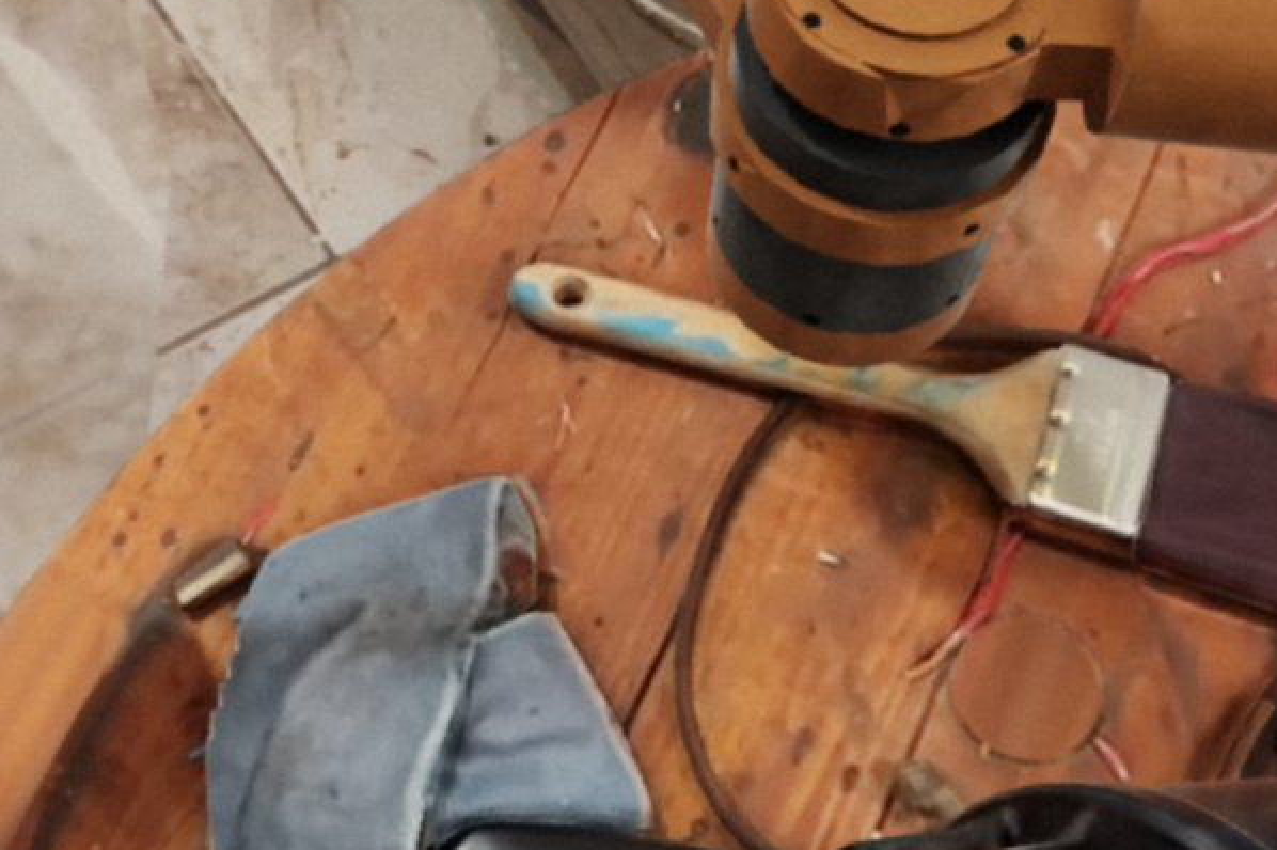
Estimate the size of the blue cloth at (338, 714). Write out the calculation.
Real size ≈ 11.2 cm
Edges: (205, 751), (576, 650)
Size in pixels = √((576 - 205)² + (751 - 650)²) = 385 px
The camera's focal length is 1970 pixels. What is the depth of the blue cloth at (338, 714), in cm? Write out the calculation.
Distance from the camera = focal length × real size / size in pixels = 1970 × 11.2 / 385 = 57.3 cm
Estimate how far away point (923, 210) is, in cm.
39.9
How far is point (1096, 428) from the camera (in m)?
0.645
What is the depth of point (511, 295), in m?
0.643
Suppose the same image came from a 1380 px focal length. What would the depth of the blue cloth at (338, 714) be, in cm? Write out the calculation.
Distance from the camera = focal length × real size / size in pixels = 1380 × 11.2 / 385 = 40.1 cm
